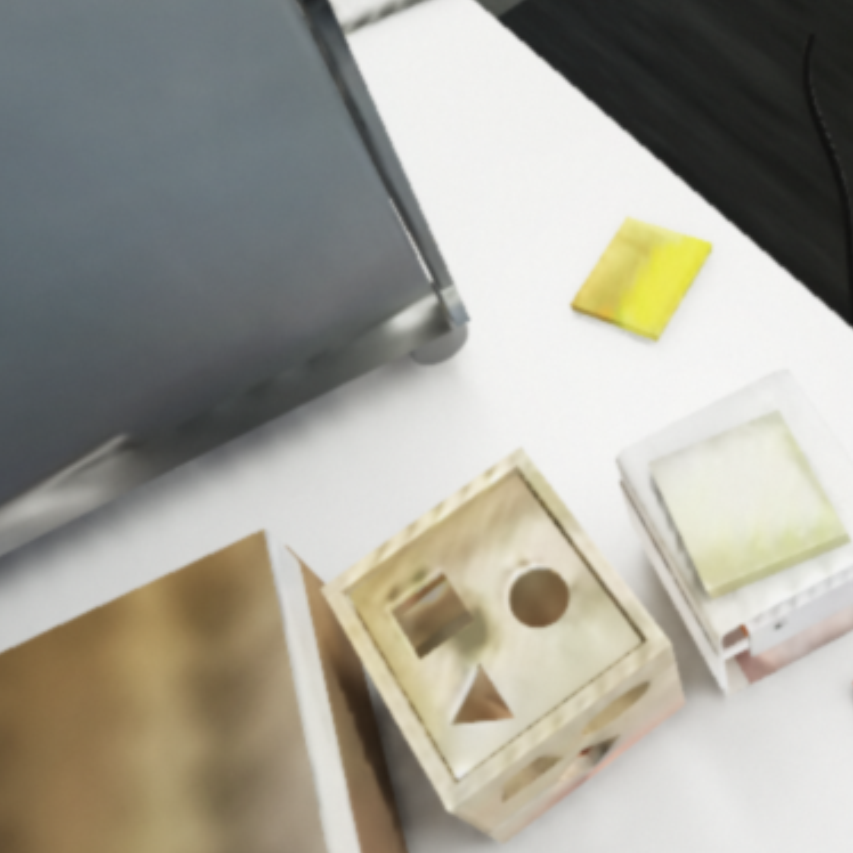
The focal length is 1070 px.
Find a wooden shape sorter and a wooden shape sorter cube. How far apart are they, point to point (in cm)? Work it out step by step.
Wooden shape sorter: at (600, 642), depth ≈ 56.7 cm
Wooden shape sorter cube: at (557, 756), depth ≈ 58.0 cm
Gap across the image ≈ 6.9 cm
Depth gap = 58.0 - 56.7 = 1.3 cm
Straight-line distance = √(gap across the image² + depth gap²) = √(6.9² + 1.3²) = 7.0 cm
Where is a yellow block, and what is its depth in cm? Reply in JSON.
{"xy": [635, 270], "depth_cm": 82.8}
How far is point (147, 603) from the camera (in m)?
0.629
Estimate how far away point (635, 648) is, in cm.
56.4
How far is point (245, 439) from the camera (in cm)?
83.6
